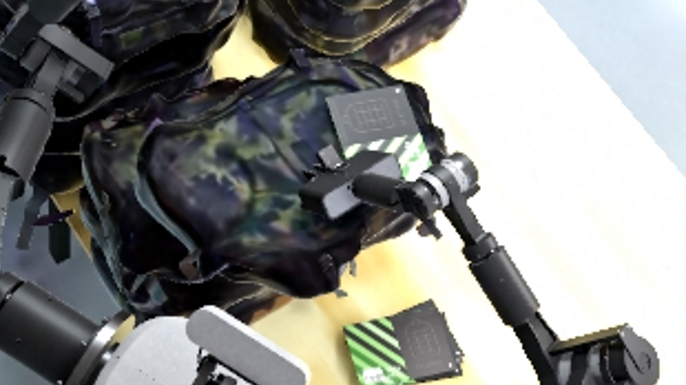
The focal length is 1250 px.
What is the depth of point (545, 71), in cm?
278.7
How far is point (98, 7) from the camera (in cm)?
209.6
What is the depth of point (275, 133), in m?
2.068
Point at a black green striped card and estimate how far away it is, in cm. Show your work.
Position in the image: (377, 350)
Endpoints: (351, 358), (446, 337)
Size in pixels = √((446 − 351)² + (358 − 337)²) = 97 px
Physical size ≈ 20.2 cm
Distance from the camera = focal length × physical size ÷ size in pixels = 1250 × 20.2 ÷ 97 = 260.3 cm
